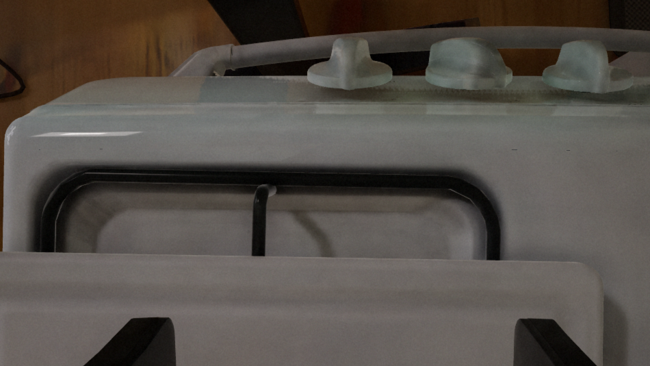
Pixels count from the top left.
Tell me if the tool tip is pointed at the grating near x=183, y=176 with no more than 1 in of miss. No.
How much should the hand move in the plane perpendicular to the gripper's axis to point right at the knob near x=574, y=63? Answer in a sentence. Aiming the tool tip at the knob near x=574, y=63 without moving forward requires 5 in to the right and 3 in up.
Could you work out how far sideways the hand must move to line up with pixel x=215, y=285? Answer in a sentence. To be in line with pixel x=215, y=285, the fingertips should slide 2 in to the left.
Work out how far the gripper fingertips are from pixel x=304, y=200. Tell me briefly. Pixel x=304, y=200 is located 8 in from the end effector's fingertips.
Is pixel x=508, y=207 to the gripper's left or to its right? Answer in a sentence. The side of the gripper that pixel x=508, y=207 is on is the right.
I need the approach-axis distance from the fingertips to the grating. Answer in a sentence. The approach depth from the fingertips to the grating is about 8 in.
